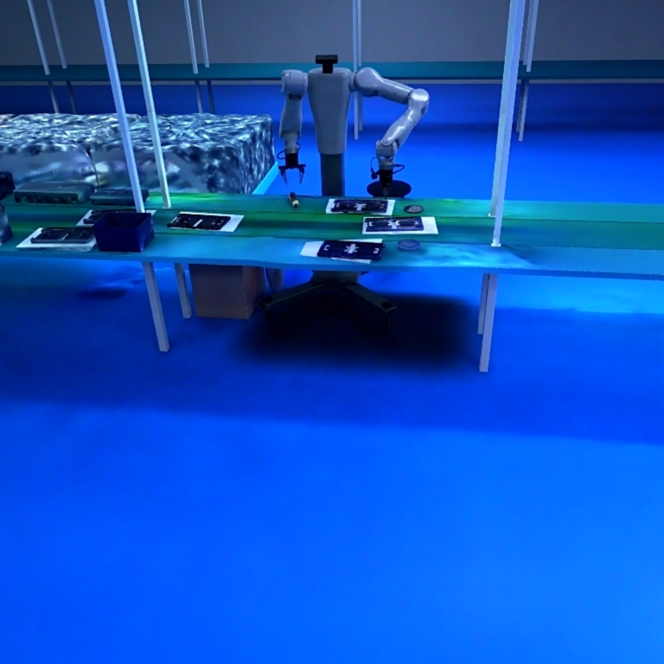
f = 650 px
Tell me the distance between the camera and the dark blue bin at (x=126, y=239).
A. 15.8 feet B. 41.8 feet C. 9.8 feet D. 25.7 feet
C. 9.8 feet
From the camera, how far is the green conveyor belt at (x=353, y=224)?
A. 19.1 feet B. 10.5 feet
B. 10.5 feet
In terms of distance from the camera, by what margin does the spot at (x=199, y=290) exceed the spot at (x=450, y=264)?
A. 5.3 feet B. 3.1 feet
B. 3.1 feet
